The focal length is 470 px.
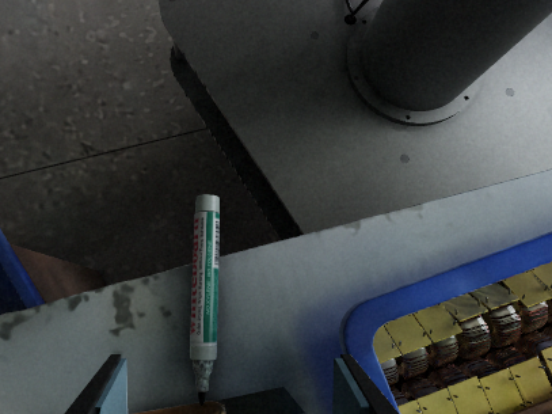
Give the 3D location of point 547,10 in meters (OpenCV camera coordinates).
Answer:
(0.248, -0.182, 0.462)

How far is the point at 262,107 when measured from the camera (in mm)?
657

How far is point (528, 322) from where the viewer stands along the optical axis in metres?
0.285

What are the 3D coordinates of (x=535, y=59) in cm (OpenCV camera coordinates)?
(37.0, -21.3, 72.1)

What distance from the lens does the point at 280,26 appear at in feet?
2.252

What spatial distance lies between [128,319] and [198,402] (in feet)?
0.219

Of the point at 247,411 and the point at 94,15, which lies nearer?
the point at 247,411

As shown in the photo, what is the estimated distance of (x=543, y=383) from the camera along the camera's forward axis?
0.901 feet

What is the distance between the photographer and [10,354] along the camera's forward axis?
277 mm

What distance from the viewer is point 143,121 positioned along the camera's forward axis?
107.2 centimetres

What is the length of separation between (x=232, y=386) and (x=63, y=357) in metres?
0.107

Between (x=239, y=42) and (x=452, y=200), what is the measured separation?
0.447m

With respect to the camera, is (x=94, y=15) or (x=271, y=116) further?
(x=94, y=15)

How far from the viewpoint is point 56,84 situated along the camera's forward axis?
1066mm

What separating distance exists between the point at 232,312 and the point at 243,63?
0.459 m

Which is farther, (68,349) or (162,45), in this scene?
(162,45)

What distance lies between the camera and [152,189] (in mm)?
1041
